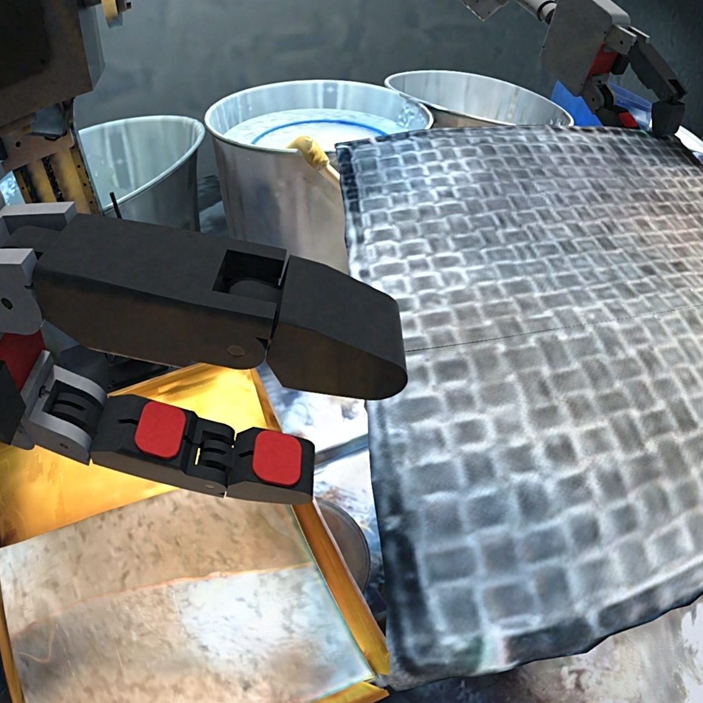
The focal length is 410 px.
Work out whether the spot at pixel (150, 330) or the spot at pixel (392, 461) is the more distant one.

Seen from the camera, of the spot at pixel (150, 330) and the spot at pixel (392, 461) the further one is the spot at pixel (392, 461).

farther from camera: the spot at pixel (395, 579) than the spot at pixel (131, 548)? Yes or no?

no

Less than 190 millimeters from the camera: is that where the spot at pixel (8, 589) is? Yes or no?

no

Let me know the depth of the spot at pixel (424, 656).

From the viewpoint of this photo, the spot at pixel (424, 656) is 151 millimeters away.

